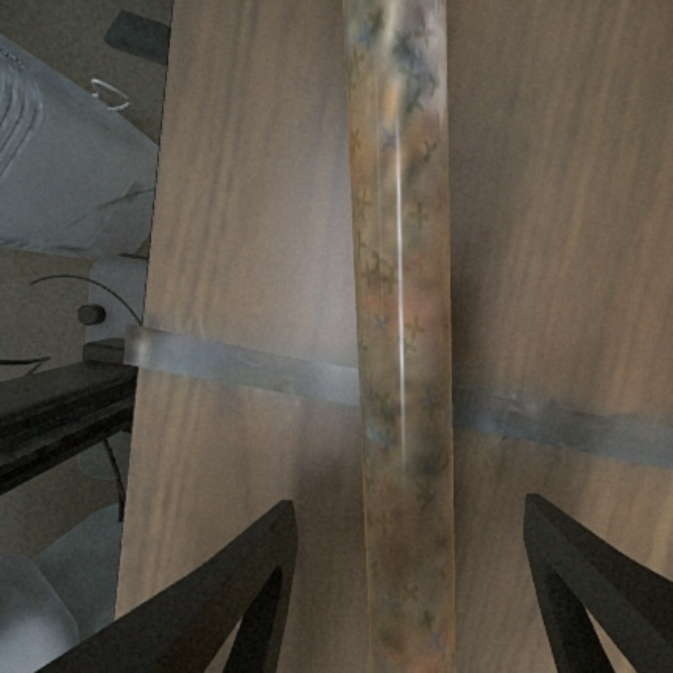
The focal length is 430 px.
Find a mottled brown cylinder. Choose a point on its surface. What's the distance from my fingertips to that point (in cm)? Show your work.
Where the fingertips would meet: pixel (409, 516), depth ~ 11.0 cm
Mottled brown cylinder: pixel (398, 156), depth ~ 12.6 cm
Ahead = object depth - fingertip depth = 12.6 - 11.0 = 1.6 cm
Right of the fingertips ~ -0.3 cm
Down from the fingertips ~ -9.9 cm
Straight-line distance = sqrt(ahead**2 + right**2 + down**2) = sqrt(1.6**2 + (-0.3)**2 + (-9.9)**2) = 10.0 cm
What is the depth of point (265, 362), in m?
0.167
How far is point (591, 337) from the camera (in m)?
0.165
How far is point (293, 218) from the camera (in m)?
0.160
